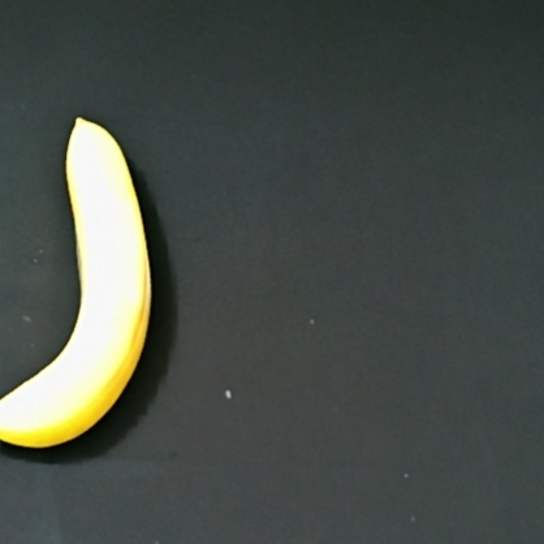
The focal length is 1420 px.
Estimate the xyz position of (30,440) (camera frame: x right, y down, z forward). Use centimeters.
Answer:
(-11.3, 7.9, 66.1)

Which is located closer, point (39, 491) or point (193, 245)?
point (39, 491)

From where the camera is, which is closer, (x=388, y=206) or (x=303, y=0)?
(x=388, y=206)

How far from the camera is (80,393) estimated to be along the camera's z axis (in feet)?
2.165

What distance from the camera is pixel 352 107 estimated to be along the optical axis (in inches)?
31.17

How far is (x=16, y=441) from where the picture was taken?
26.06 inches

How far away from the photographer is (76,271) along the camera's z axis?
72.7 cm

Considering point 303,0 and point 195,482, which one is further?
point 303,0

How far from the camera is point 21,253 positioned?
2.389ft

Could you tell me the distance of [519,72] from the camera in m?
0.815

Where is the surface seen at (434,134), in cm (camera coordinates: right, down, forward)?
(9.0, -7.6, 78.9)

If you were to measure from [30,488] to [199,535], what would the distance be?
0.084 meters

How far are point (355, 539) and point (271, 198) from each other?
19.1 cm

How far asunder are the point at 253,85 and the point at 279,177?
0.061 m

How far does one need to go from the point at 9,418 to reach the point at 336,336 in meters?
0.174

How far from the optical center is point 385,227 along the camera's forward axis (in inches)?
29.86

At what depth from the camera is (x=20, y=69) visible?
2.557 ft

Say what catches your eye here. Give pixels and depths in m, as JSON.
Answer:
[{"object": "yellow banana", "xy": [47, 422], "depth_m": 0.655}]
